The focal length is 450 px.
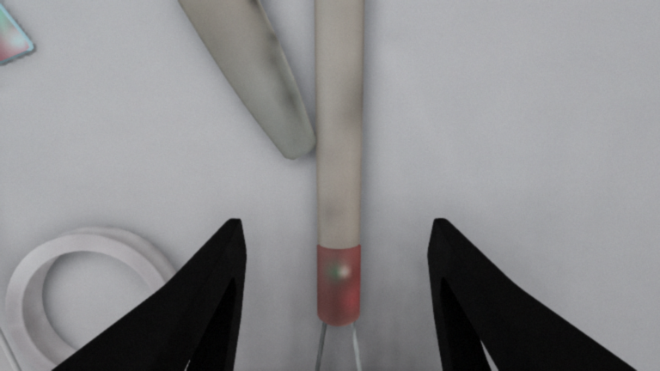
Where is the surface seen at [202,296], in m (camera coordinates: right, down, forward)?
(-0.024, 0.021, 0.084)

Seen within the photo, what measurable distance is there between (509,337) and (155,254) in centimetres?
11.9

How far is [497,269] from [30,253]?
0.465 feet

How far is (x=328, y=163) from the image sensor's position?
0.459ft

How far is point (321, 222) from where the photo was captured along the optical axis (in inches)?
5.73

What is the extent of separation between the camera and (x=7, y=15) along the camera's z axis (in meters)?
0.141

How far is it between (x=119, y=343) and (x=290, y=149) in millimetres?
82

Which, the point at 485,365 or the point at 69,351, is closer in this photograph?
the point at 485,365

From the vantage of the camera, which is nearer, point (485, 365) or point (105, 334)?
point (105, 334)

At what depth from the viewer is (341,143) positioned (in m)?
0.138

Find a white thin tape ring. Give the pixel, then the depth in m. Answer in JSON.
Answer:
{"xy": [26, 324], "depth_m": 0.152}

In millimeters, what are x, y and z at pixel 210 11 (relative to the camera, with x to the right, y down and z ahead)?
(-34, -50, 130)

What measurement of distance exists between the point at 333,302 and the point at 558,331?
3.41 inches

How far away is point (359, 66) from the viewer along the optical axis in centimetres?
13.6

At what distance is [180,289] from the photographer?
0.082 m

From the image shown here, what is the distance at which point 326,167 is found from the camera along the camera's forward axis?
0.461 feet

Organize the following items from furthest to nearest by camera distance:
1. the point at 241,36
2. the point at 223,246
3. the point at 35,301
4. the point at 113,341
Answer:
1. the point at 35,301
2. the point at 241,36
3. the point at 223,246
4. the point at 113,341

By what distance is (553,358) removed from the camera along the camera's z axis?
0.065 metres
